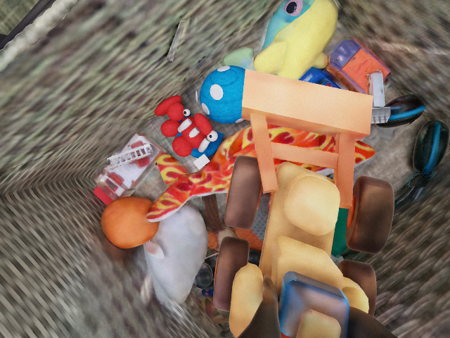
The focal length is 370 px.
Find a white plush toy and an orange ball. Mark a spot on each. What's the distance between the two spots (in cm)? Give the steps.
White plush toy: pixel (188, 230), depth: about 51.4 cm
Orange ball: pixel (131, 232), depth: about 50.5 cm
Difference in the image plane: about 7.6 cm
Depth difference = 51.4 - 50.5 = 0.9 cm
Total distance = sqrt(difference in the image plane^2 + depth difference^2) = sqrt(7.6^2 + 0.9^2) = 7.7 cm
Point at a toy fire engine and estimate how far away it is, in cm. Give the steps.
Position in the image: (148, 151)
Opposite edges: (100, 199), (151, 138)
Size in the image = sqrt((151 - 100)^2 + (199 - 138)^2) = 80 px
Physical size: about 11.8 cm
Distance = focal length * physical size / size in the image = 370 * 11.8 / 80 = 54.6 cm
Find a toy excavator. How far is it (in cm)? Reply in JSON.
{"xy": [299, 273], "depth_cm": 13.7}
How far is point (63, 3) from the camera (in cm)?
22.4
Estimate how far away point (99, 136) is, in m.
0.50
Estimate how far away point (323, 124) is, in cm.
16.0
